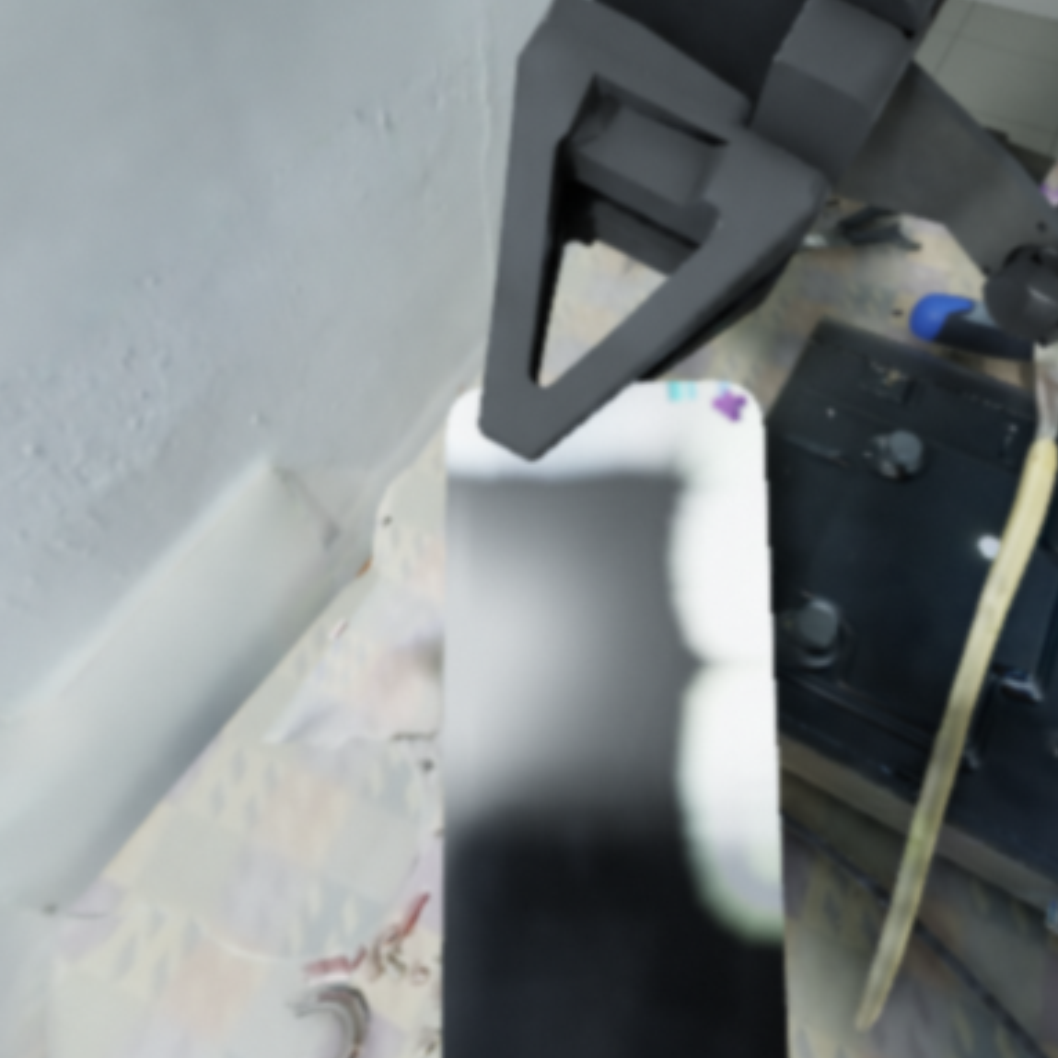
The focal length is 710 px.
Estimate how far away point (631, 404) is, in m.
0.155
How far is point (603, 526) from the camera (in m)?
0.153
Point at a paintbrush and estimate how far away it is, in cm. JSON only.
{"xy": [1037, 482], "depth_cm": 29.2}
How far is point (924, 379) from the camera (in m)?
0.332
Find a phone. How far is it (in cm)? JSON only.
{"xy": [578, 733], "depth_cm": 15.0}
